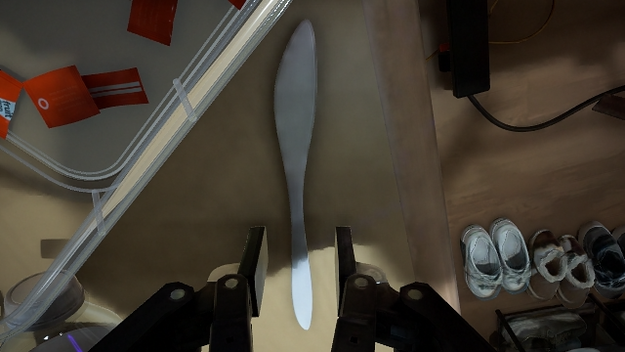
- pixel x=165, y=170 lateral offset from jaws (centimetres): 6.5 left
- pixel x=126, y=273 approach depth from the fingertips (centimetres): 1.0
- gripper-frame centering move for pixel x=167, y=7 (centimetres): 5.1 left / 10.5 up
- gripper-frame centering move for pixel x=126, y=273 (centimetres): 9.6 left / 2.7 down
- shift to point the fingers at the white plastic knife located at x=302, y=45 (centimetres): 0.2 right / 9.1 up
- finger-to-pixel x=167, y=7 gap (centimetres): 11.7
